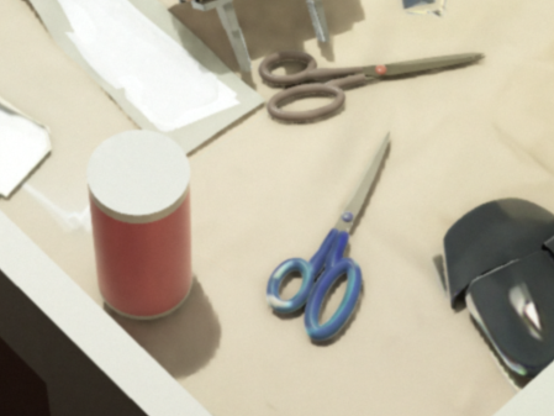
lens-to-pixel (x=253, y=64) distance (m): 1.79
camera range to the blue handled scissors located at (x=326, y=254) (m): 1.66
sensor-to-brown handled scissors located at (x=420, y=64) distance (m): 1.78
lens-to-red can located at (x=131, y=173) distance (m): 1.52
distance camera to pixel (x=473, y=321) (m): 1.65
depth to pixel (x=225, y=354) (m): 1.62
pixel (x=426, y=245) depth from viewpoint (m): 1.69
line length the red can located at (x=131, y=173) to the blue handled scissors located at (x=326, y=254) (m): 0.22
